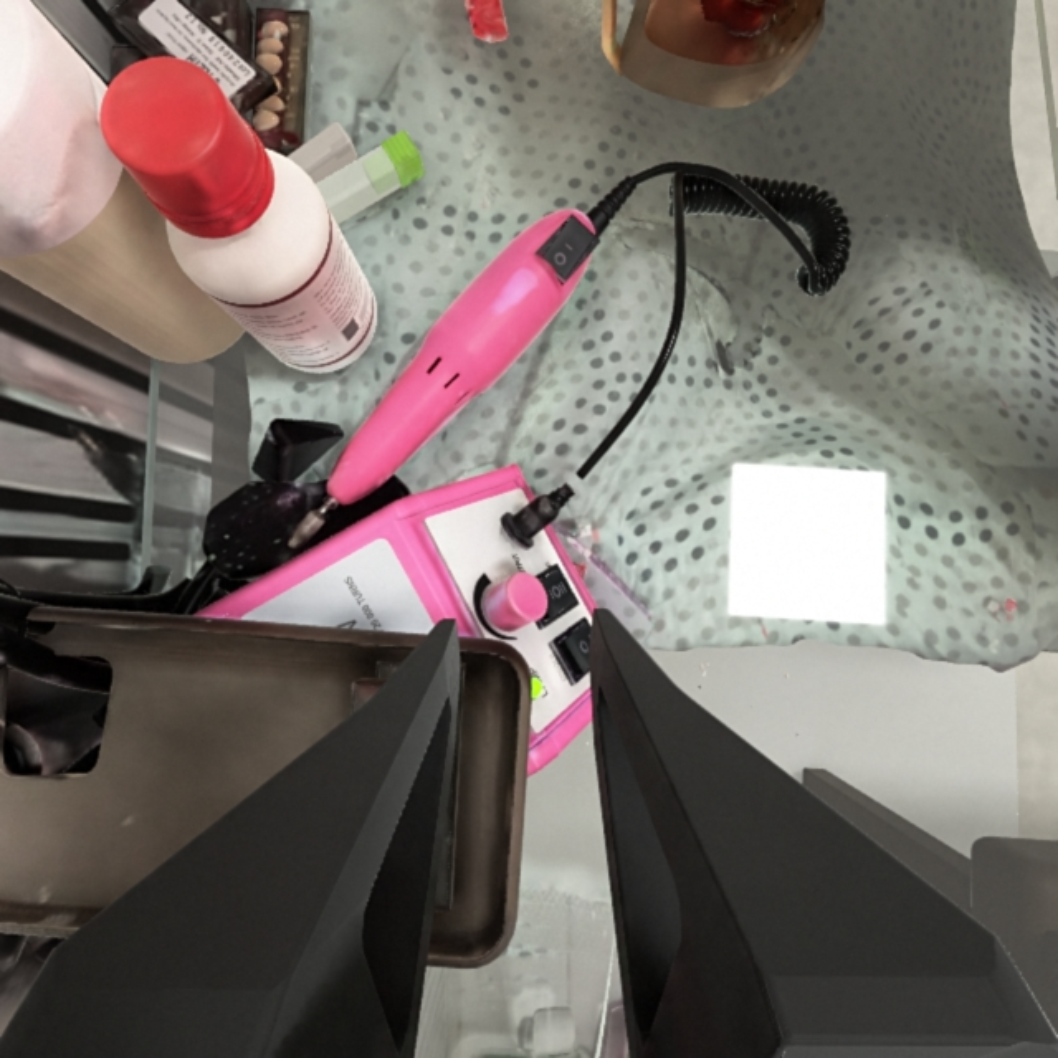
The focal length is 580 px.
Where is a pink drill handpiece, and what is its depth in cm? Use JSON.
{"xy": [480, 331], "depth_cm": 19.5}
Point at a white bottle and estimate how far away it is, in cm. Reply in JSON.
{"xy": [336, 311], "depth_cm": 19.0}
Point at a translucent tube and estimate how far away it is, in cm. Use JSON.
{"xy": [351, 197], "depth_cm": 22.2}
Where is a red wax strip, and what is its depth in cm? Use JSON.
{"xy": [485, 25], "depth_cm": 23.4}
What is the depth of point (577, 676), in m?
0.178
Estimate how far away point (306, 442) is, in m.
0.204
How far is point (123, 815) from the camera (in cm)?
15.4
